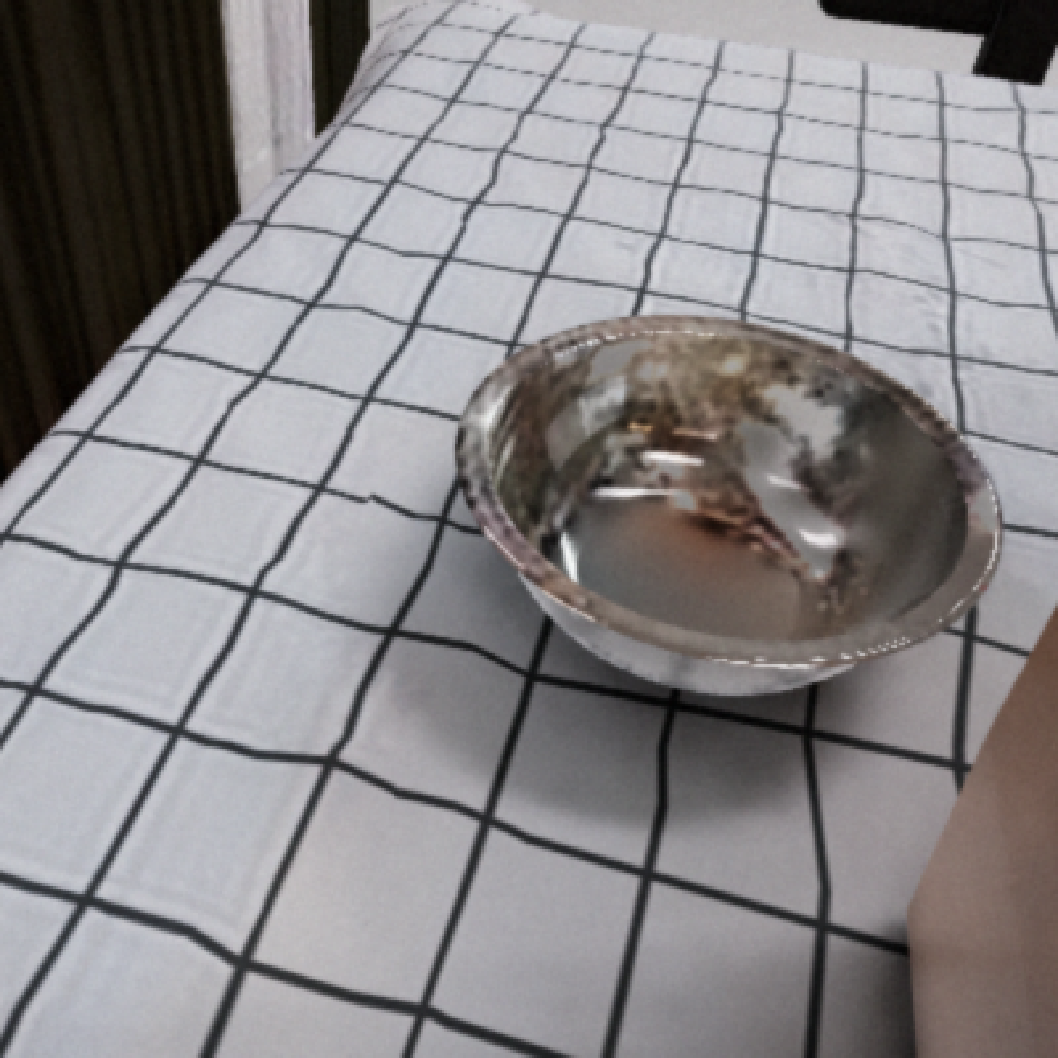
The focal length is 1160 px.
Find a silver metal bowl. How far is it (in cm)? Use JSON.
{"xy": [829, 480], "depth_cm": 33.4}
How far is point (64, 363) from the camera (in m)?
0.816
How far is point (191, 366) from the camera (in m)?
0.390
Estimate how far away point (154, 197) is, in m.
0.892
